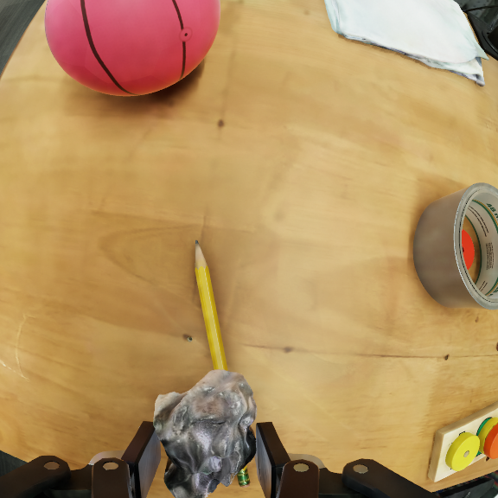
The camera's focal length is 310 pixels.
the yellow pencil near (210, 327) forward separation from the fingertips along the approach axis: 6.3 centimetres.
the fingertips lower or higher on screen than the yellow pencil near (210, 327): Lower.
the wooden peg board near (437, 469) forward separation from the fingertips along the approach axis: 5.6 centimetres.
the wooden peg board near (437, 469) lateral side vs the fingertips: Right.
